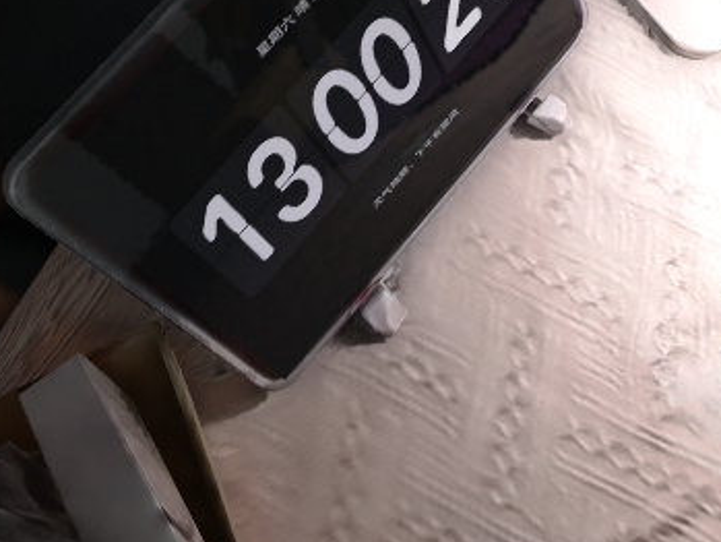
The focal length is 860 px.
(1) Out of point column 5, row 483 and point column 393, row 63, which is closer in?
Solution: point column 5, row 483
(2) Of the black digital clock at column 265, row 102 and point column 467, row 19, which has the smaller depth?
Solution: black digital clock at column 265, row 102
(3) What distance separates point column 459, row 48 from the camera? (in cm) Leave out the unit.
Solution: 38.6
(4) Find the distance between point column 129, row 437 and the camera. (in cm) Leave out the unit.
Solution: 33.6
(5) What's the camera depth reading for point column 310, row 71? (in cm) Leave out the unit.
Solution: 33.8
(6) dist the black digital clock at column 265, row 102 to point column 310, row 71? (in cm) Leave out the unit.
Solution: 2.3
(7) Point column 317, row 3 — depth? (in cm) Leave out the unit.
Solution: 32.4
